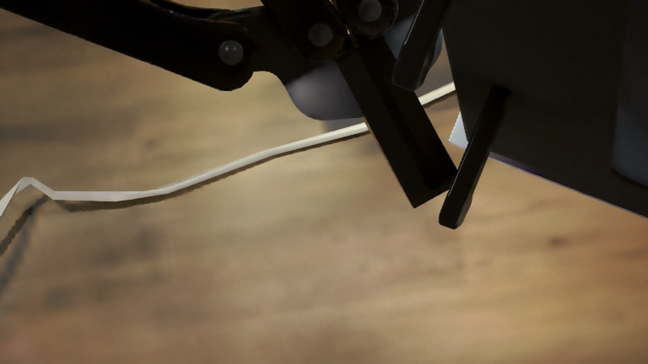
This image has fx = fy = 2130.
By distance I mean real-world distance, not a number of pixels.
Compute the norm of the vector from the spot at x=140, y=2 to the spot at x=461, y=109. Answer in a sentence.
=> A string stretched from the spot at x=140, y=2 to the spot at x=461, y=109 would measure 0.087 m.
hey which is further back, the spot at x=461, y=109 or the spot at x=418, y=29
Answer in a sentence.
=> Between the spot at x=461, y=109 and the spot at x=418, y=29, the more distant from the lens is the spot at x=461, y=109.
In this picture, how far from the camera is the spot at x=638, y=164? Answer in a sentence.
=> From the viewpoint of this photo, the spot at x=638, y=164 is 0.476 m away.
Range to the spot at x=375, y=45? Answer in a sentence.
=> The distance from the camera to the spot at x=375, y=45 comes out to 0.453 m.
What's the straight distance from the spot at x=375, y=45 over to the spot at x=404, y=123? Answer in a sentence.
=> In the real scene, the spot at x=375, y=45 and the spot at x=404, y=123 are separated by 0.018 m, point to point.
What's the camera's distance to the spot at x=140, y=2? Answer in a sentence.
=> The distance from the camera to the spot at x=140, y=2 is 0.442 m.
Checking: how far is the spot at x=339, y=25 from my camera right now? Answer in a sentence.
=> The image puts the spot at x=339, y=25 at a depth of 0.448 m.
